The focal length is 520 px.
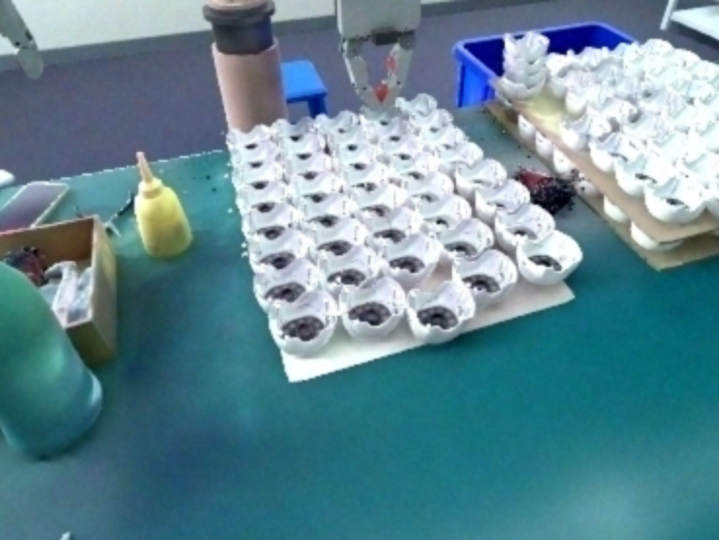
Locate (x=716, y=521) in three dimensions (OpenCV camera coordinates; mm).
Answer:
(327, 218, 512)

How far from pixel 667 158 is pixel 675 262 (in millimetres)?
166

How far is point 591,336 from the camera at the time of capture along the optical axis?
64.9 cm

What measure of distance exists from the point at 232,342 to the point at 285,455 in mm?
158

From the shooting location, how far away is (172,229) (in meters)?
0.737

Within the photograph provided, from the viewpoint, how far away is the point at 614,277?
71.1cm

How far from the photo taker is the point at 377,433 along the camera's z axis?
0.582 m

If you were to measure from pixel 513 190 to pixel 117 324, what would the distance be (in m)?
0.594

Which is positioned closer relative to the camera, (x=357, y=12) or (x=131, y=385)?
(x=131, y=385)

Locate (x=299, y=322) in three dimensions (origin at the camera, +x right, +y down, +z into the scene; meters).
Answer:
(-0.072, 0.055, 0.674)

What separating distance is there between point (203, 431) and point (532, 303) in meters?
0.418

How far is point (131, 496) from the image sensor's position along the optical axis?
55.3 cm

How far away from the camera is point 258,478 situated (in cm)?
55.8

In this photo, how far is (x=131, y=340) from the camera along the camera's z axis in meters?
0.675

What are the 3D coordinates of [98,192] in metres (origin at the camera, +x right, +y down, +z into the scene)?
(-0.437, -0.144, 0.884)

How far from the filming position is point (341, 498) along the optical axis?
54.2cm

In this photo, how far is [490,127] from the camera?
0.986 metres

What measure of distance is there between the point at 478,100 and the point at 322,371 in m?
1.140

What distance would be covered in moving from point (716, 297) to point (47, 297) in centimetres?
86.0
